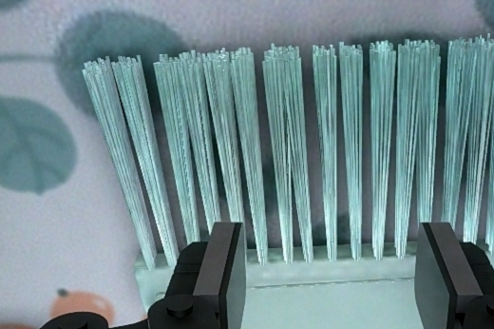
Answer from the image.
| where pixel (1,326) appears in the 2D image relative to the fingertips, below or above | below |
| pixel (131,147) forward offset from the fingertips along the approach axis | 3.8 cm |
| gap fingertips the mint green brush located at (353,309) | 4.9 cm |
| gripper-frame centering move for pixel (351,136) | right 0.6 cm / up 2.3 cm |
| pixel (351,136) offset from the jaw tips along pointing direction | 2.9 cm |
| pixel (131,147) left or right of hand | left |
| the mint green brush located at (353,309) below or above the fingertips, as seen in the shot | below |
